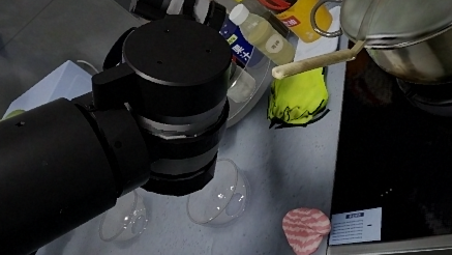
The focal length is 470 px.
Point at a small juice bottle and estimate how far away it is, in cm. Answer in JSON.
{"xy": [261, 27], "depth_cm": 96.4}
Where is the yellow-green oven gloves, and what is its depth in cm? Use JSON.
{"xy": [299, 101], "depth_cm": 91.1}
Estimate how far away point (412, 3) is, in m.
0.576
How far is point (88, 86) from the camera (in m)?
1.451
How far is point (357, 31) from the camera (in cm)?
64.1
